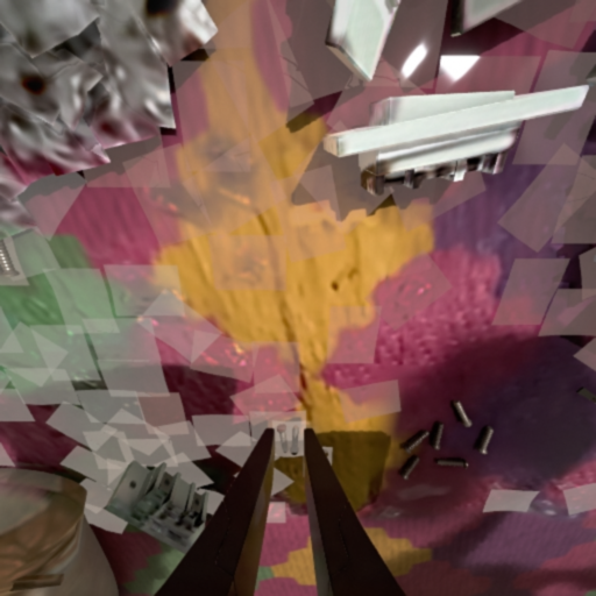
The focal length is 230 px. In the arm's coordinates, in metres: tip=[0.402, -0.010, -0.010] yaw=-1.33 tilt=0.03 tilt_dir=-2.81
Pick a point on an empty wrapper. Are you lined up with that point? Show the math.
Empty wrapper: pixel (165, 311)
Spot straight below the gripper: (287, 419)
Offset right in the image ≈ -0.048 m
Offset up in the image ≈ 0.060 m
Image right, in the arm's axes = (cos(yaw), sin(yaw)) = (cos(-1.33), sin(-1.33)) = (0.238, -0.971)
Image up, in the arm's axes = (-sin(yaw), cos(yaw)) = (0.971, 0.238)
Move = offset right × image right + offset up × image up = -0.048 × (0.238, -0.971) + 0.060 × (0.971, 0.238) = (0.047, 0.061) m
Target = tip + move = (0.402, -0.010) + (0.047, 0.061) = (0.449, 0.051) m
Length of the move = √(0.047² + 0.061²) = 0.077 m
Lined up (within 0.02 m)? 0.077 ≥ 0.02, so no
